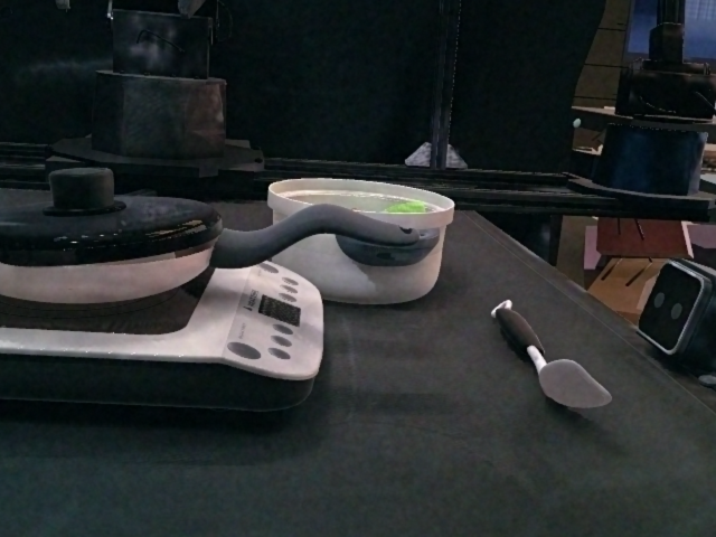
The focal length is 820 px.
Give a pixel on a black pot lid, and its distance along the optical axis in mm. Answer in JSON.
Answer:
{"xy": [134, 232], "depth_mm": 312}

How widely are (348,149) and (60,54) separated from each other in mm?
355

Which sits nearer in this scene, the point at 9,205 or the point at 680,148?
the point at 9,205

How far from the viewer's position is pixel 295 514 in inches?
10.08

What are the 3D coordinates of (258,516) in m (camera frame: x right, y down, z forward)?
(-0.031, 0.077, 0.254)

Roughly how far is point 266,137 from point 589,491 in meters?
0.81

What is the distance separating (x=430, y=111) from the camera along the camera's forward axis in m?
1.01

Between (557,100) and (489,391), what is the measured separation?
78.7cm

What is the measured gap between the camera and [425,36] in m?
0.98

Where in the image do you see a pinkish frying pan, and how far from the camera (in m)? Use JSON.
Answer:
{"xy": [82, 283], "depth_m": 0.305}

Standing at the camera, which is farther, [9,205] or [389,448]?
[9,205]

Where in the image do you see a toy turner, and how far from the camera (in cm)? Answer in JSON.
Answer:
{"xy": [570, 387], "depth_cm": 33.0}

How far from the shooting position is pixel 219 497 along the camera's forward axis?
263mm

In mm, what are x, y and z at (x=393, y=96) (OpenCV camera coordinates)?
(43, -210, 1001)

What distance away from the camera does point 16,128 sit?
0.97m

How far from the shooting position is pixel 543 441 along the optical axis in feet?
1.04

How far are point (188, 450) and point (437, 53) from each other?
29.59 inches

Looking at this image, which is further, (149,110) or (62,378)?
(149,110)

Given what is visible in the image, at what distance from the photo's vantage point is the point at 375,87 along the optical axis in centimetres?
100.0

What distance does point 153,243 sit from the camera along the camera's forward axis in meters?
0.31
